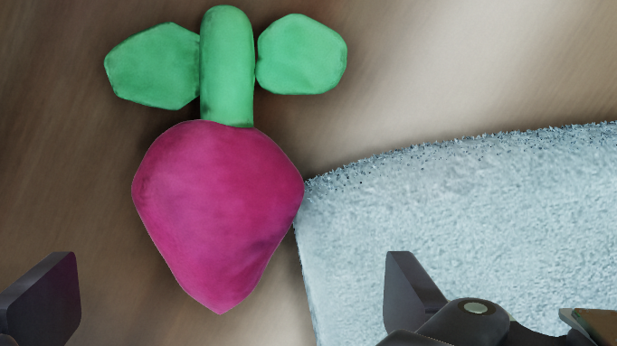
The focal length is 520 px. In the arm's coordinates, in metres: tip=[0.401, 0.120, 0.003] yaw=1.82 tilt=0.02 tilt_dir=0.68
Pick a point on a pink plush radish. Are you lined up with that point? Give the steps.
Pink plush radish: pixel (216, 251)
Spot straight below the gripper: (242, 240)
Offset right in the picture ~ -0.008 m
Offset up in the picture ~ -0.004 m
Picture right, in the arm's axes = (cos(yaw), sin(yaw)) = (cos(1.82), sin(1.82)) = (-0.247, 0.969)
Picture up, in the arm's axes = (-sin(yaw), cos(yaw)) = (-0.969, -0.247)
Move = offset right * picture right + offset up * picture up = -0.008 * (-0.247, 0.969) + (-0.004) * (-0.969, -0.247) = (0.006, -0.007) m
Target = tip + move = (0.401, 0.120) + (0.006, -0.007) = (0.407, 0.113) m
Distance to move = sqrt(0.006**2 + (-0.007)**2) = 0.009 m
Lined up (within 0.02 m)? 0.009 < 0.02, so yes
